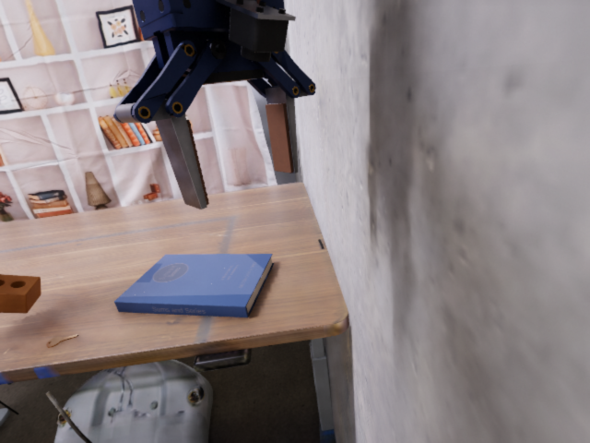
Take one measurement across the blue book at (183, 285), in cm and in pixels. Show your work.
True size ~ 25.0 cm
Edges: (130, 285), (263, 285)
Size in pixels = 263 - 130 = 133 px
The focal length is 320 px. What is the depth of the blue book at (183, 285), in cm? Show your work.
Depth = focal length * true size / size in pixels = 320 * 25.0 / 133 = 60.2 cm
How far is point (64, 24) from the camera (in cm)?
93.9
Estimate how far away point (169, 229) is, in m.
0.886
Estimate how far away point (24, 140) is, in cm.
103.0
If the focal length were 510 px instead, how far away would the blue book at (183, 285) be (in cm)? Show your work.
Depth = focal length * true size / size in pixels = 510 * 25.0 / 133 = 95.9 cm
